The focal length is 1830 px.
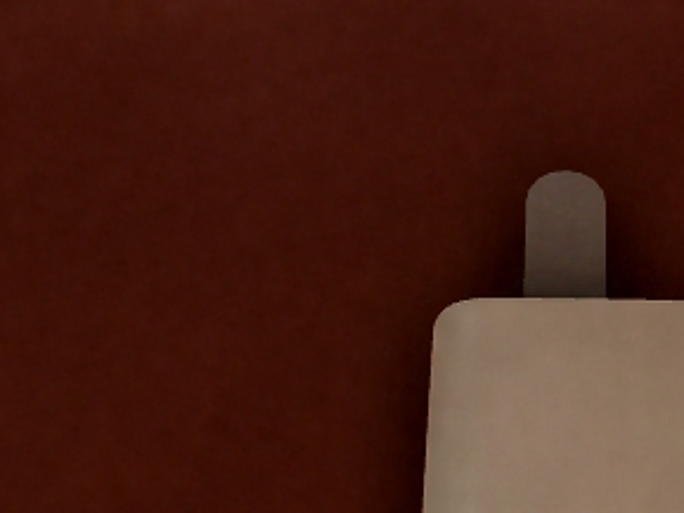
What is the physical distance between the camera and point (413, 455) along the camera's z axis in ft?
0.520

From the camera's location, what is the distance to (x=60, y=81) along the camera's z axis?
7.20 inches

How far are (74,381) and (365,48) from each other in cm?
4.5

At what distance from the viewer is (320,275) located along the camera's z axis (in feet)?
0.554

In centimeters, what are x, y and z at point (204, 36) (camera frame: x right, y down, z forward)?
(-1.4, -2.2, 18.5)

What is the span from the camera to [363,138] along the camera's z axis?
17.7cm

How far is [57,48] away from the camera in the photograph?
18.5cm

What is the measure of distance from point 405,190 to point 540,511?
54mm

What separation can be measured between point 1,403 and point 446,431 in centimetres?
5.1

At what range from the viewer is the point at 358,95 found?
0.589ft

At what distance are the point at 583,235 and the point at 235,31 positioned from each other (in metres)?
0.054

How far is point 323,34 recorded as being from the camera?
0.184 m

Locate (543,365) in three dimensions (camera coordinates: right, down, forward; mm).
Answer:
(14, 8, 131)

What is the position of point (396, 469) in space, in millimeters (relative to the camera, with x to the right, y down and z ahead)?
(5, 18, 158)

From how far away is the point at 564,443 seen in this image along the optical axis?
0.418ft

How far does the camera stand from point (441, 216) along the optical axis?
17.1cm
